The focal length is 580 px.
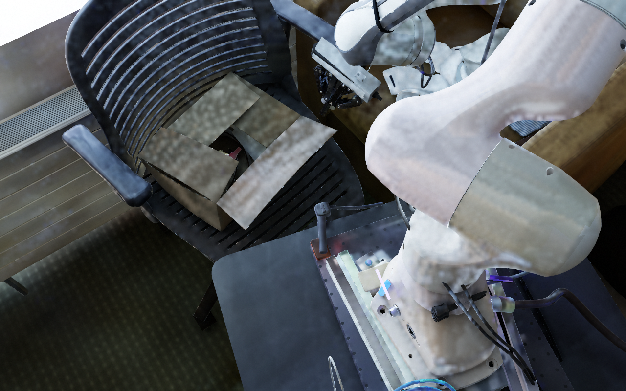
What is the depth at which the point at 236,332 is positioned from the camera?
0.938 meters

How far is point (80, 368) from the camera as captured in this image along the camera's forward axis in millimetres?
1649

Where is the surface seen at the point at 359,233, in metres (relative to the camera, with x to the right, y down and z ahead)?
(0.080, 0.066, 0.995)

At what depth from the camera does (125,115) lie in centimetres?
123.7

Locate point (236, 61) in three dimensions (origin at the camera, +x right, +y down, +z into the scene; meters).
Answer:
(-0.184, -0.321, 1.401)

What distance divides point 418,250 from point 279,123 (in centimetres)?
69.8

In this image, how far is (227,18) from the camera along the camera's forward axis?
1299 mm

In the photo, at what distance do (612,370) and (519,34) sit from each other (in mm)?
597

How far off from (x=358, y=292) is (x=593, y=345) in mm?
380

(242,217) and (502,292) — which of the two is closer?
(502,292)

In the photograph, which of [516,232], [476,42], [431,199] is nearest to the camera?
[516,232]

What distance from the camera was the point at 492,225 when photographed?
565mm

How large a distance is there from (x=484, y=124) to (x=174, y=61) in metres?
0.901

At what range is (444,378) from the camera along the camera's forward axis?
2.745ft

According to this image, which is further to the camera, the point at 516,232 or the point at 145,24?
the point at 145,24

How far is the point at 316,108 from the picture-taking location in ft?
5.684

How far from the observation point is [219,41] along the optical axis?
1.336 meters
